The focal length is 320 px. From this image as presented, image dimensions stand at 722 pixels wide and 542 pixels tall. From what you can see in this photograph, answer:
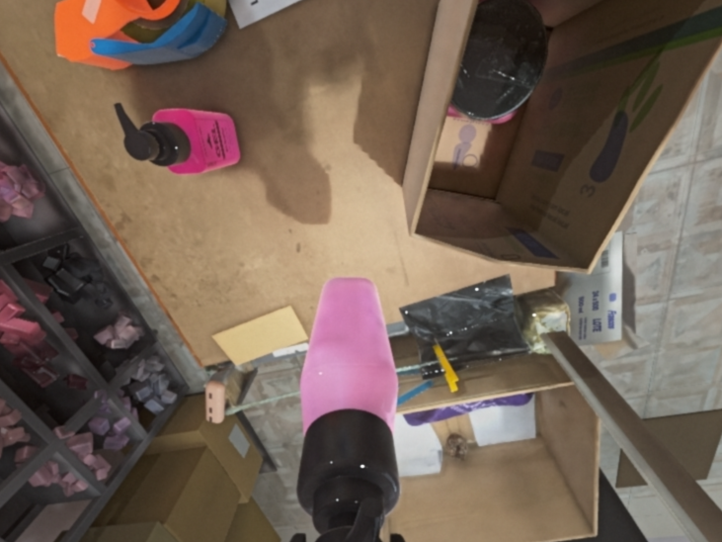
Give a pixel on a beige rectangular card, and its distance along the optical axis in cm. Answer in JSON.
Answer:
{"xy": [272, 336], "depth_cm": 51.5}

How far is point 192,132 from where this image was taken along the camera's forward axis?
12.25 inches

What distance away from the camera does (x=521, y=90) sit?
0.318m

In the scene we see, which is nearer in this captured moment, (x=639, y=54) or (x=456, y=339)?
(x=639, y=54)

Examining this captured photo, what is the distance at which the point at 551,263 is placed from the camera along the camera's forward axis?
0.707ft

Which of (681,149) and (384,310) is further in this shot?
(681,149)

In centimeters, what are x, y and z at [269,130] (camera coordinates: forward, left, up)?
(40.6, 10.9, 16.2)

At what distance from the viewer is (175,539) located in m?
1.189

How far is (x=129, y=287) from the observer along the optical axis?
1562 millimetres

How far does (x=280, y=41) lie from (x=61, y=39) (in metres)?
0.205

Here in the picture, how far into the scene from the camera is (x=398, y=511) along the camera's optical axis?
28.74 inches

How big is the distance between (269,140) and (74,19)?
19.3 centimetres

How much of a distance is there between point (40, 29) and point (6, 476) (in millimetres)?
1669

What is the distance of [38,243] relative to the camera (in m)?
1.251

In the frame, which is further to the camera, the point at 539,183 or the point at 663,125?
the point at 539,183

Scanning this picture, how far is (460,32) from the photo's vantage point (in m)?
0.180

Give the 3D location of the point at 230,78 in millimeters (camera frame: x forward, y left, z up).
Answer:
(388, 146, 211)

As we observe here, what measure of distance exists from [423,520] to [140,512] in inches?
49.22

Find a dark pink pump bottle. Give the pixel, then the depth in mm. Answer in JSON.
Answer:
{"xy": [210, 153], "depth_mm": 339}
